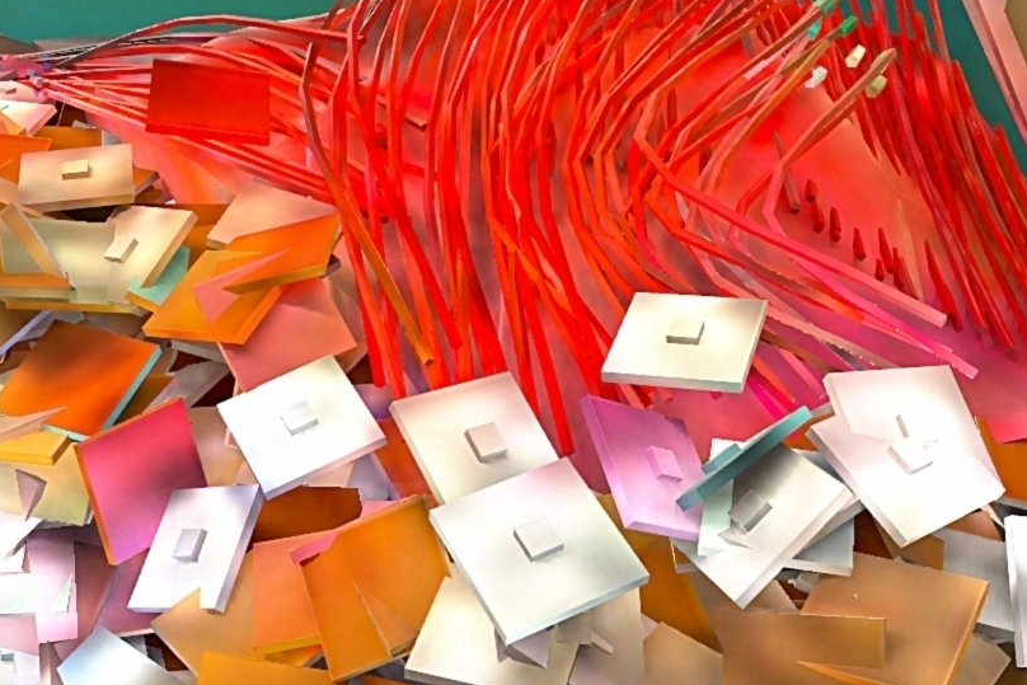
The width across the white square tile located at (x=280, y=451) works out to 22 millimeters.
